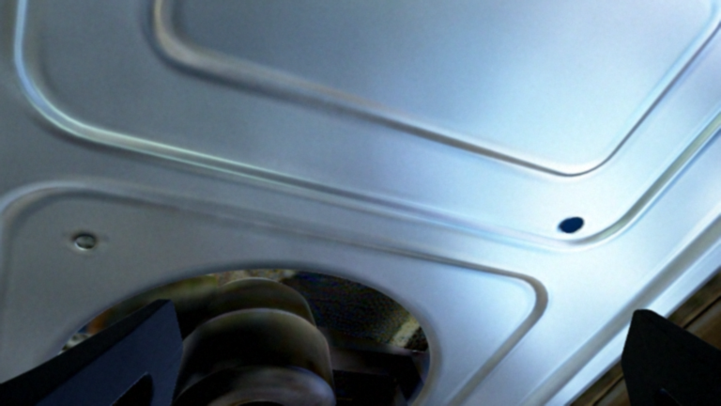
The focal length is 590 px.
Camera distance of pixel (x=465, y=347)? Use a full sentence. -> Pixel (x=465, y=347) has a depth from the camera of 25.5cm.
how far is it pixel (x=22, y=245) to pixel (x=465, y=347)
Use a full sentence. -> From pixel (x=22, y=245) to pixel (x=465, y=347) it is 17.4cm.
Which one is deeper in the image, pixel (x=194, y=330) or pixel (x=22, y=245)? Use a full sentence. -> Between pixel (x=22, y=245) and pixel (x=194, y=330), the greater distance from the camera belongs to pixel (x=194, y=330).
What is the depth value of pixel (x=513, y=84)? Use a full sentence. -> The camera depth at pixel (x=513, y=84) is 16.6cm.
